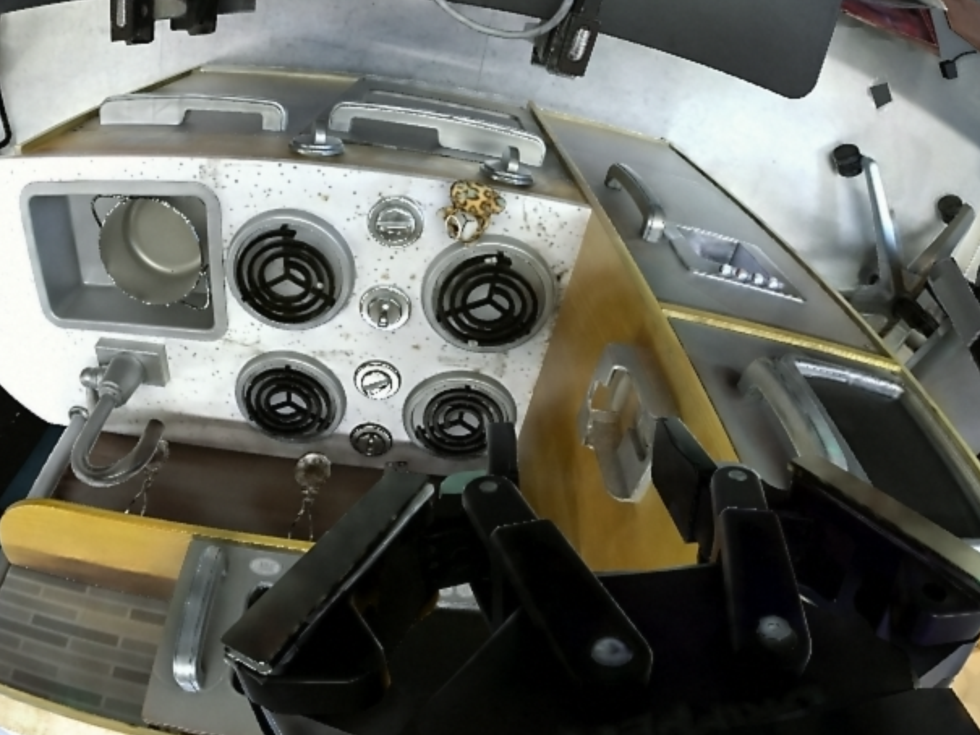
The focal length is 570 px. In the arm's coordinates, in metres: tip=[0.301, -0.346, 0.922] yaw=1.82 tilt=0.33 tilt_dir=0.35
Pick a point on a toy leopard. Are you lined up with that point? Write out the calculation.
Toy leopard: pixel (477, 214)
Where the gripper would land: (478, 64)
Offset right in the picture ≈ -0.022 m
Offset up in the picture ≈ -0.069 m
Picture right, in the arm's axes = (cos(yaw), sin(yaw)) = (cos(1.82), sin(1.82)) = (-0.247, 0.969)
Picture up, in the arm's axes = (-sin(yaw), cos(yaw)) = (-0.969, -0.247)
Move = offset right * picture right + offset up * picture up = -0.022 * (-0.247, 0.969) + (-0.069) * (-0.969, -0.247) = (0.072, -0.004) m
Target = tip + move = (0.301, -0.346) + (0.072, -0.004) = (0.373, -0.350) m
Length of the move = sqrt(0.072^2 + (-0.004)^2) = 0.072 m
Lined up (within 0.02 m)? 0.072 >= 0.02, so no
